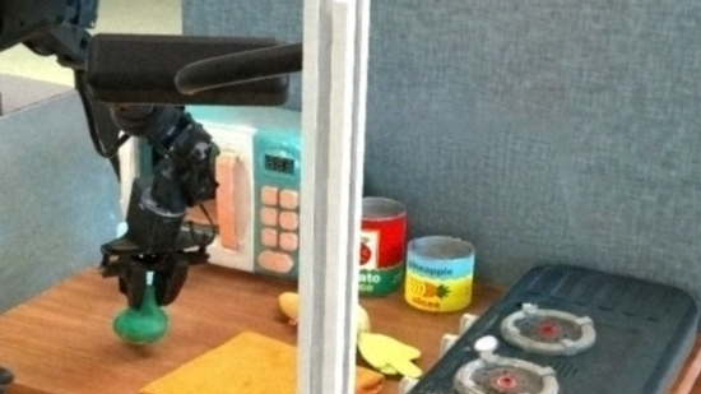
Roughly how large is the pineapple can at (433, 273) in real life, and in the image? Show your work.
True span ≈ 6.6 cm
Opposite edges: (406, 272), (472, 275)
Span in the image = √((472 - 406)² + (275 - 272)²) = 66 px
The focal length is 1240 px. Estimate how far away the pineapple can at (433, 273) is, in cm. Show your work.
Distance = focal length × true span / span in the image = 1240 × 6.6 / 66 = 124.0 cm
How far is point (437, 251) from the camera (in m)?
1.249
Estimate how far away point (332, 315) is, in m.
0.535
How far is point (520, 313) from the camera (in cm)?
112.1
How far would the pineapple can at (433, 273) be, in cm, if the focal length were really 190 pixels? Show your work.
Distance = focal length × true span / span in the image = 190 × 6.6 / 66 = 19.0 cm
